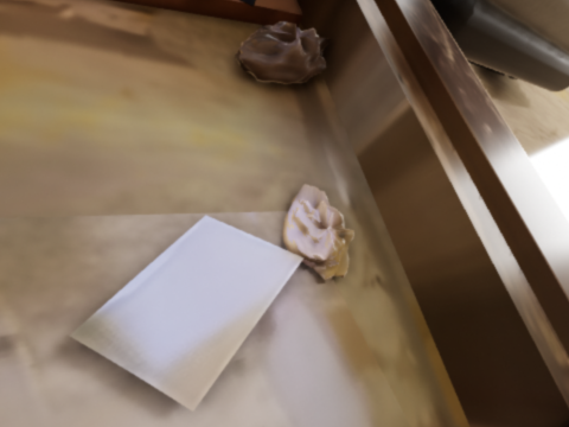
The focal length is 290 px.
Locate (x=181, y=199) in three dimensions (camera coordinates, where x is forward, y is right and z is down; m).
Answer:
(0.182, -0.062, -0.009)

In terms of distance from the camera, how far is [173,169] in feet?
0.615

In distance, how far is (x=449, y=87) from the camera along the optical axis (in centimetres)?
22.2

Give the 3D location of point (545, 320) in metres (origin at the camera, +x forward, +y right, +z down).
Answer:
(0.174, 0.170, 0.070)

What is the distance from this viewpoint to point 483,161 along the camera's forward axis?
0.657 ft

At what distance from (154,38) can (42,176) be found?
13.5 cm

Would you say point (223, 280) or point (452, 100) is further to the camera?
point (452, 100)

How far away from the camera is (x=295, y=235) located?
0.626 feet

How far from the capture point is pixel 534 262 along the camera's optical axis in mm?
180

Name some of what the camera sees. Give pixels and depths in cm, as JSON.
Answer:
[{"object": "white rectangular slab", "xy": [138, 332], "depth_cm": 12.6}]

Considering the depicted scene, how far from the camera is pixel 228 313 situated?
0.143 m

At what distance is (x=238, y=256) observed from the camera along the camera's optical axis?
156 millimetres

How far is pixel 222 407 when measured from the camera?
14.5cm

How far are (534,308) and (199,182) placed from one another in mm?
232

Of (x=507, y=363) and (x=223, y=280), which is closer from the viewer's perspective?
(x=223, y=280)

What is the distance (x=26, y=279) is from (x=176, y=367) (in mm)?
77

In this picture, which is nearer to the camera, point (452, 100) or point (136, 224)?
point (136, 224)

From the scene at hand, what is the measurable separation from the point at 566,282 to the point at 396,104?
170 mm
